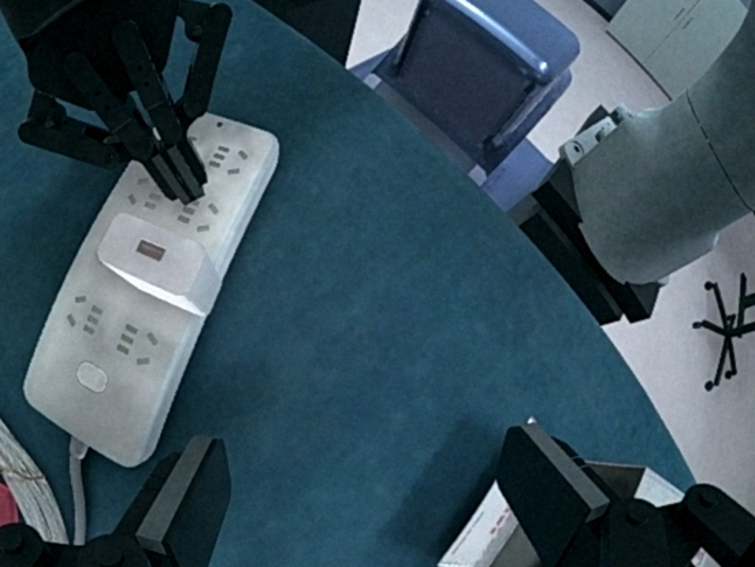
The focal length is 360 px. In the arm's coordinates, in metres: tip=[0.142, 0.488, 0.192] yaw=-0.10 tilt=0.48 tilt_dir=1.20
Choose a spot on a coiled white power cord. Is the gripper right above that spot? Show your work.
Coiled white power cord: pixel (7, 451)
Where the gripper would land: (316, 413)
Gap right in the picture ≈ -0.215 m
Gap up in the picture ≈ -0.057 m
Picture right, in the arm's axes = (cos(yaw), sin(yaw)) = (cos(-0.10), sin(-0.10)) = (0.995, -0.100)
Picture up, in the arm's axes = (-sin(yaw), cos(yaw)) = (0.100, 0.995)
Move = gap right × picture right + gap up × picture up = -0.215 × (0.995, -0.100) + (-0.057) × (0.100, 0.995) = (-0.220, -0.035) m
Target = tip + move = (0.142, 0.488) + (-0.220, -0.035) = (-0.078, 0.453) m
Length of the move = √((-0.220)² + (-0.035)²) = 0.223 m
Lined up (within 0.02 m)? 0.223 ≥ 0.02, so no
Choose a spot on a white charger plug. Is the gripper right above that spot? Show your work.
White charger plug: pixel (159, 273)
Where the gripper would land: (316, 413)
Gap right in the picture ≈ -0.077 m
Gap up in the picture ≈ 0.064 m
Picture right, in the arm's axes = (cos(yaw), sin(yaw)) = (cos(-0.10), sin(-0.10)) = (0.995, -0.100)
Picture up, in the arm's axes = (-sin(yaw), cos(yaw)) = (0.100, 0.995)
Move = gap right × picture right + gap up × picture up = -0.077 × (0.995, -0.100) + 0.064 × (0.100, 0.995) = (-0.070, 0.071) m
Target = tip + move = (0.142, 0.488) + (-0.070, 0.071) = (0.072, 0.559) m
Length of the move = √((-0.070)² + 0.071²) = 0.100 m
Lined up (within 0.02 m)? 0.100 ≥ 0.02, so no
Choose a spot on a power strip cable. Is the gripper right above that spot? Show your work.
Power strip cable: pixel (77, 492)
Where the gripper would land: (316, 413)
Gap right in the picture ≈ -0.153 m
Gap up in the picture ≈ -0.069 m
Picture right, in the arm's axes = (cos(yaw), sin(yaw)) = (cos(-0.10), sin(-0.10)) = (0.995, -0.100)
Picture up, in the arm's axes = (-sin(yaw), cos(yaw)) = (0.100, 0.995)
Move = gap right × picture right + gap up × picture up = -0.153 × (0.995, -0.100) + (-0.069) × (0.100, 0.995) = (-0.159, -0.053) m
Target = tip + move = (0.142, 0.488) + (-0.159, -0.053) = (-0.017, 0.435) m
Length of the move = √((-0.159)² + (-0.053)²) = 0.168 m
Lined up (within 0.02 m)? 0.168 ≥ 0.02, so no
